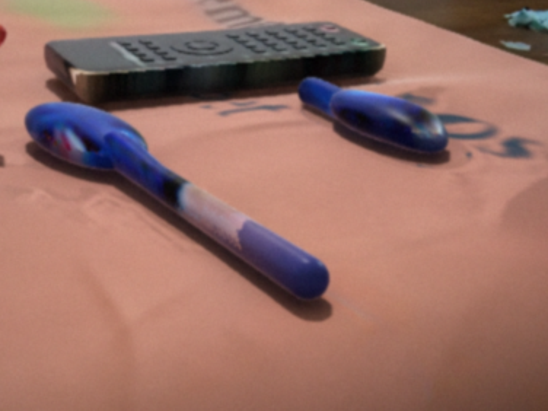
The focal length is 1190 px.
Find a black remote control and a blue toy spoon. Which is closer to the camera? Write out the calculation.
Black remote control: pixel (279, 64), depth: about 58.0 cm
Blue toy spoon: pixel (96, 133), depth: about 44.8 cm
Compare the depths: 44.8 < 58.0
Answer: blue toy spoon
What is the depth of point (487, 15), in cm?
258.0
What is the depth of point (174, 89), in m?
0.561
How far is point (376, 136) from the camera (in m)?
0.476
